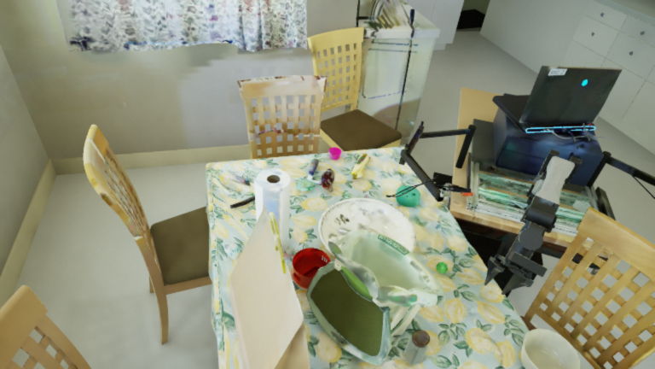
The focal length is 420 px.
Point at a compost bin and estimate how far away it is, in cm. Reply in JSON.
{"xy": [349, 294], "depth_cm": 107.8}
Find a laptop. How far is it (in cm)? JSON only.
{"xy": [571, 101], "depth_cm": 168.9}
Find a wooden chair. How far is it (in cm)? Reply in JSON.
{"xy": [641, 259], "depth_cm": 130.4}
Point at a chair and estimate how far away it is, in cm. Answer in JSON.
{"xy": [171, 239], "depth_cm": 179.7}
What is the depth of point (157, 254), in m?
1.75
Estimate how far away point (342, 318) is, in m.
1.11
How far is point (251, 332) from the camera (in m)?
1.00
